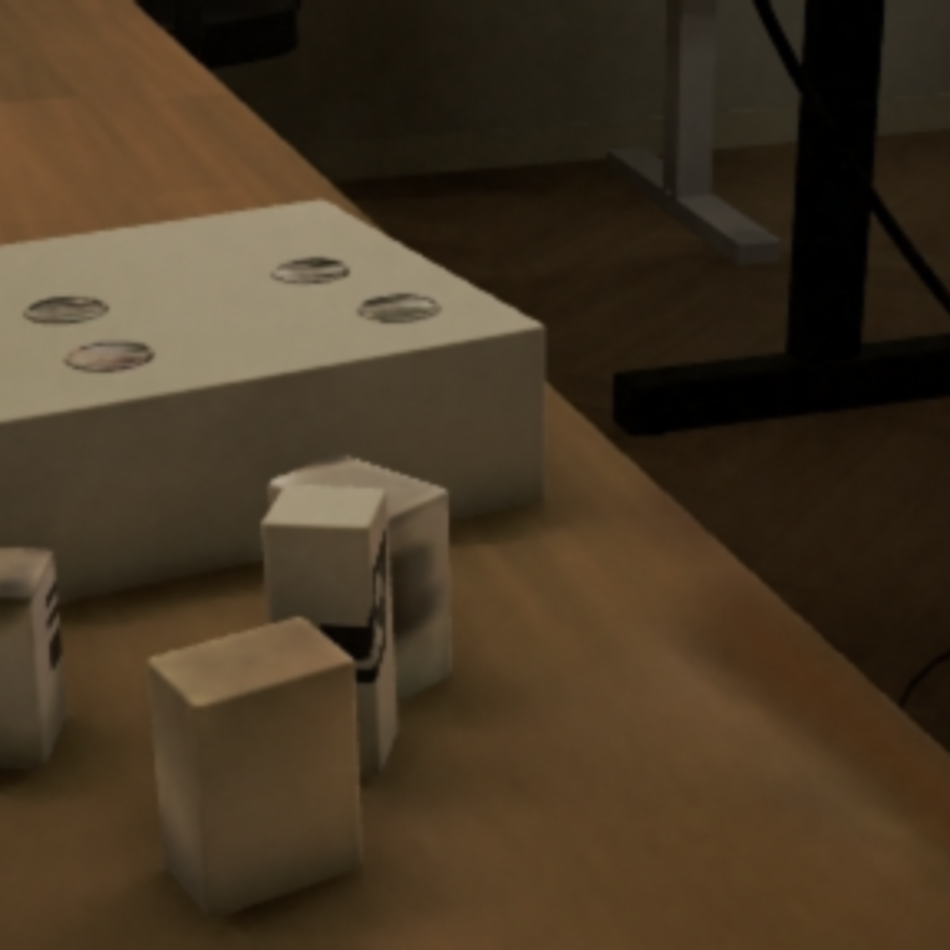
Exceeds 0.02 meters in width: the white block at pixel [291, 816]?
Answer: yes
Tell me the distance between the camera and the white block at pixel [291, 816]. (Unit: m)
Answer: 0.409
